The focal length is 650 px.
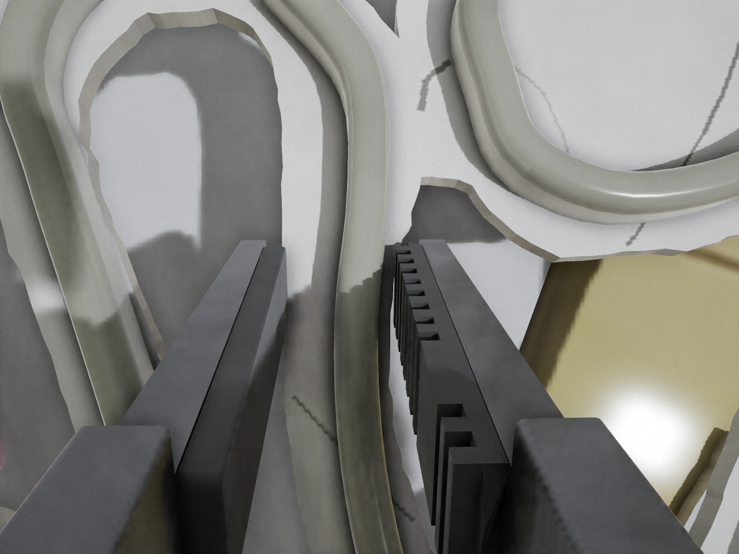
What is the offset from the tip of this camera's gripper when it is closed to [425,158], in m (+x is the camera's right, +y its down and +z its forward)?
(0.013, -0.019, 0.004)

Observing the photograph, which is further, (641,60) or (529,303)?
(529,303)

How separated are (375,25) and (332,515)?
0.075 meters

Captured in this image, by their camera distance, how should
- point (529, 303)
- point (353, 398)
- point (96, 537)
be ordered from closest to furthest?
point (96, 537) < point (353, 398) < point (529, 303)

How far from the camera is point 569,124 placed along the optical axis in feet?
0.336

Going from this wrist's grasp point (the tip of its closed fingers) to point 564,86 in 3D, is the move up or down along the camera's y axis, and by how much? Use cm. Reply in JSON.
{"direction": "up", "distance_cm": 3.1}

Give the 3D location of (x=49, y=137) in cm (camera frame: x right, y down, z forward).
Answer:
(-4.4, -1.9, 8.9)

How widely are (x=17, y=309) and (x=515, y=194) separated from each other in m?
0.110

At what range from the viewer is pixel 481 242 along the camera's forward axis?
0.480ft

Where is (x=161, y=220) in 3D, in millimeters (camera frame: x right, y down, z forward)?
(-46, -13, 145)

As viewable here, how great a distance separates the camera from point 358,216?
89mm

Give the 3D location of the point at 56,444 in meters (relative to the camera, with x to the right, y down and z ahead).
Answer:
(-0.067, 0.036, 0.141)

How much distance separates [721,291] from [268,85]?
0.115 m

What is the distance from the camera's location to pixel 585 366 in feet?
0.494

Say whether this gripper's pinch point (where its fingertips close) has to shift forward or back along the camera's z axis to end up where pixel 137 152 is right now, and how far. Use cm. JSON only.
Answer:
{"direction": "forward", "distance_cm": 4.9}

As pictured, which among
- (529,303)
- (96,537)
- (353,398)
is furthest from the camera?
(529,303)

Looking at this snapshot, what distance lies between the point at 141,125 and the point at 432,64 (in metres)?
0.075

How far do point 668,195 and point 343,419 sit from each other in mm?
54

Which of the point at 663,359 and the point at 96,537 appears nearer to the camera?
the point at 96,537

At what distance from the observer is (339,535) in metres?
0.092

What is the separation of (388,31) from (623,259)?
0.083 m

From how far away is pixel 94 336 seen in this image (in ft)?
0.280

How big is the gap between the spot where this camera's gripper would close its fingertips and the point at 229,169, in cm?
6.2

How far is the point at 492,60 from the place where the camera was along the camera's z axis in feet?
0.304

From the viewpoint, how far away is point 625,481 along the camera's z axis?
0.121 ft

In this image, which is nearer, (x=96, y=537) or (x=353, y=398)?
(x=96, y=537)

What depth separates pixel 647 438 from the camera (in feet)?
0.491
